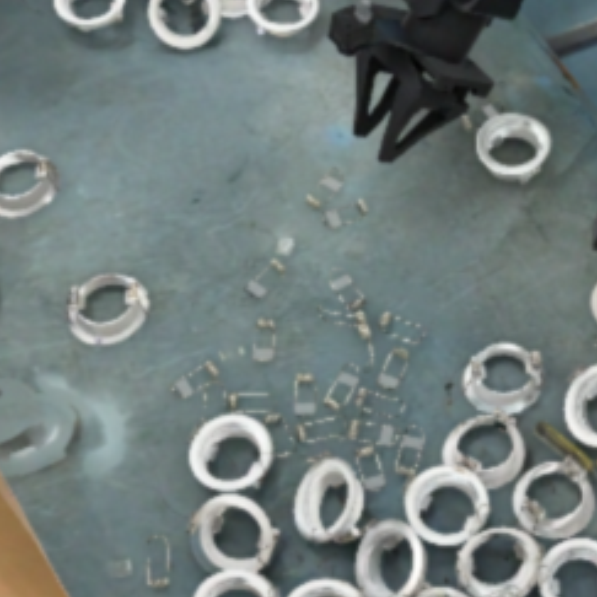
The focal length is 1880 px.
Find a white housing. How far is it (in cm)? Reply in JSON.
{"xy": [512, 463], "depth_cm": 142.5}
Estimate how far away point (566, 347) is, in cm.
148.8
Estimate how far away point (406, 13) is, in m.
1.501
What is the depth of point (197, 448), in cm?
140.9
